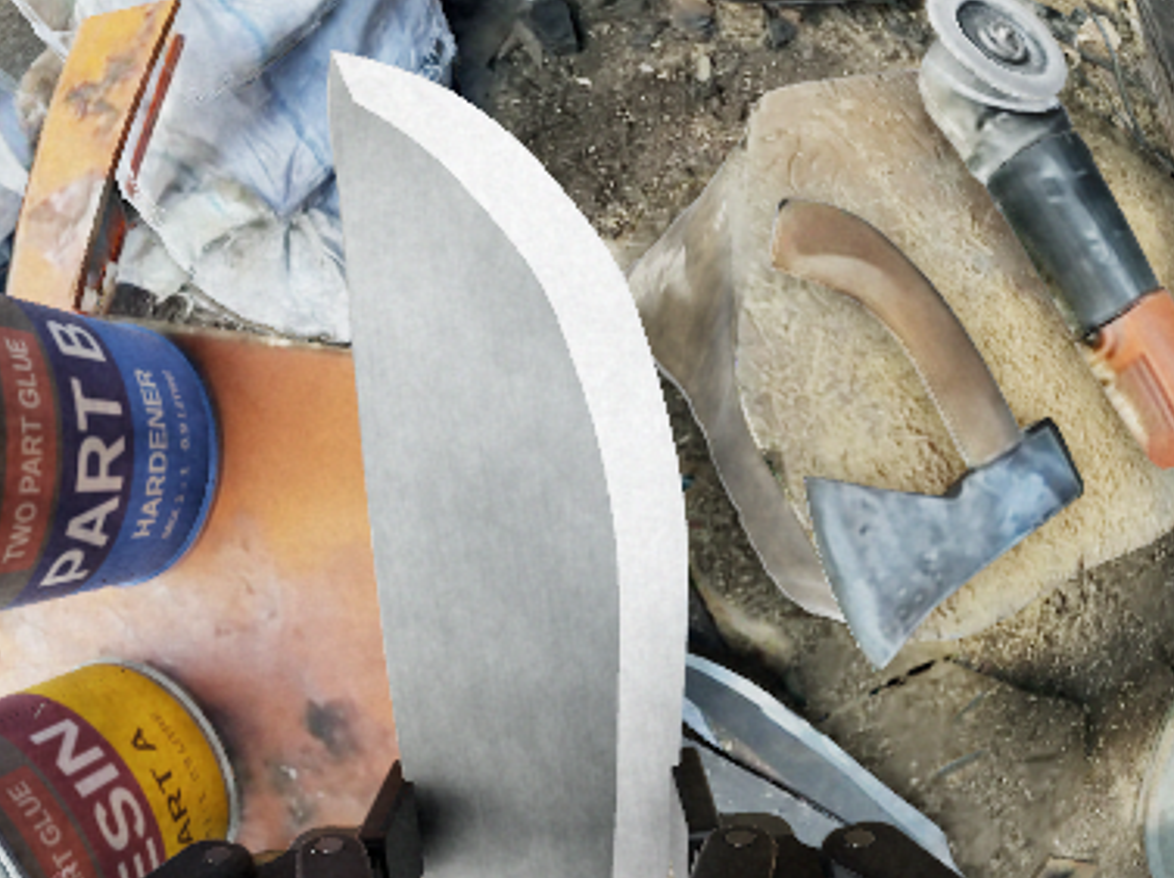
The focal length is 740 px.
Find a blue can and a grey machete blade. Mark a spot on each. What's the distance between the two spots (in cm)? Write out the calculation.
Blue can: at (54, 502), depth: about 16.0 cm
Grey machete blade: at (524, 481), depth: about 13.4 cm
Difference across the image: about 12.2 cm
Depth difference = 16.0 - 13.4 = 2.6 cm
Straight-line distance = sqrt(difference across the image^2 + depth difference^2) = sqrt(12.2^2 + 2.6^2) = 12.5 cm
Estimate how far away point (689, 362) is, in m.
0.460
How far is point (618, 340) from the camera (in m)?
0.132
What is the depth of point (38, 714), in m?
0.185
